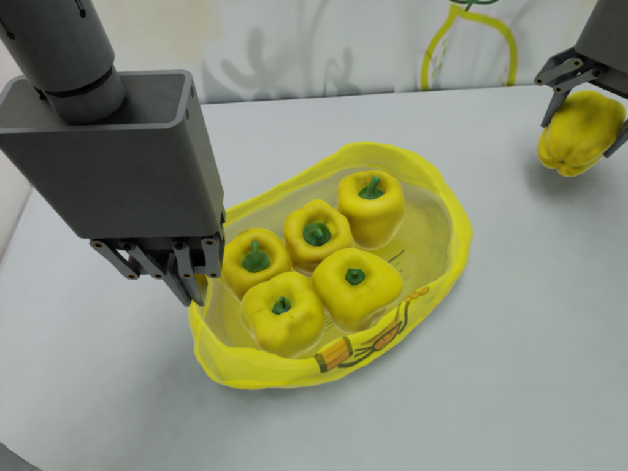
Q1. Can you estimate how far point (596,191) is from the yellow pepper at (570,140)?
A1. 111 mm

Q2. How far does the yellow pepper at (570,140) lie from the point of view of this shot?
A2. 474 mm

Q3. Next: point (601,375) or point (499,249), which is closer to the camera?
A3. point (601,375)

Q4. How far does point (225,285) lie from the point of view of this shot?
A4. 455 mm

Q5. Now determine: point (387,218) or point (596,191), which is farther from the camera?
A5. point (596,191)

